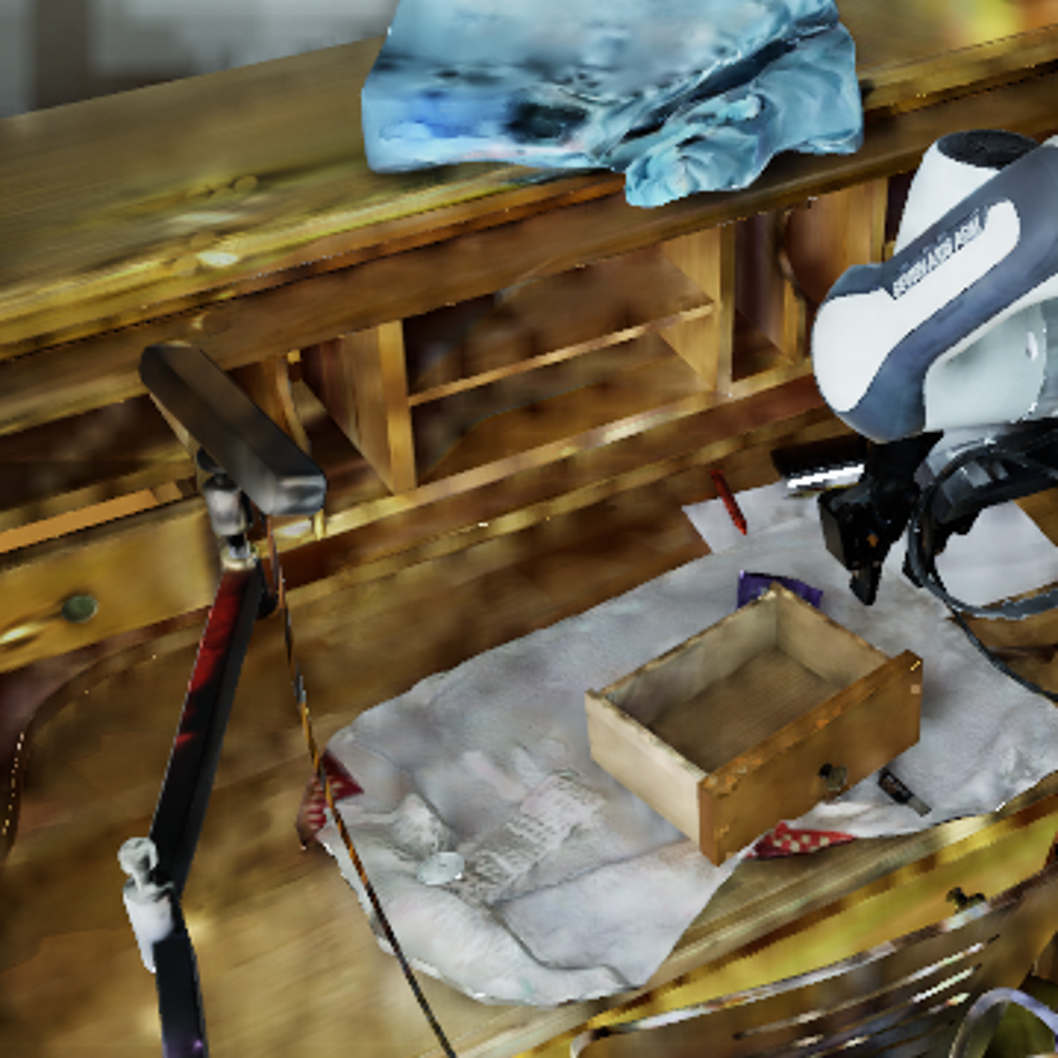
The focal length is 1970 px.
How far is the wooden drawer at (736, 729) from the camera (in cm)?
147.4
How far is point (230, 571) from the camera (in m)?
1.180
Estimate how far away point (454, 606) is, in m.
1.616
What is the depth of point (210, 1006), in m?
1.300
